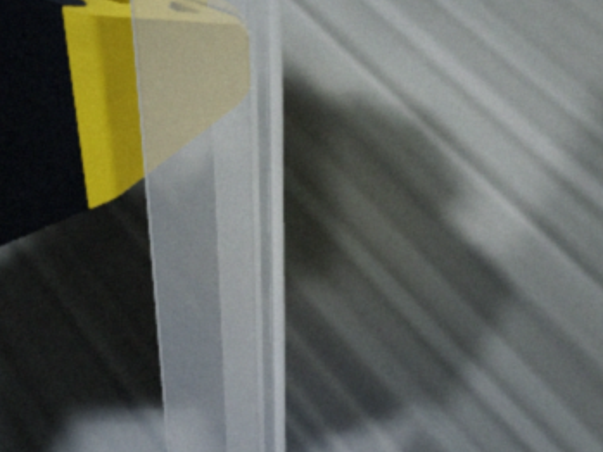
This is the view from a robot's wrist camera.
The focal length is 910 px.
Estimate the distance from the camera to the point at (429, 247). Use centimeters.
around 31.5 centimeters

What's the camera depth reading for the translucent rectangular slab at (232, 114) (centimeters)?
around 7.2 centimeters

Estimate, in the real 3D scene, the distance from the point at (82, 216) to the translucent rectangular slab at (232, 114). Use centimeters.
around 28.2 centimeters

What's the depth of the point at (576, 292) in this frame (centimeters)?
around 30.2 centimeters

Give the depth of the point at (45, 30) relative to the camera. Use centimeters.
around 14.1 centimeters

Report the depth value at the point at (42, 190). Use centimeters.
around 15.4 centimeters

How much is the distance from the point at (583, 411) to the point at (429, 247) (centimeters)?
around 7.2 centimeters

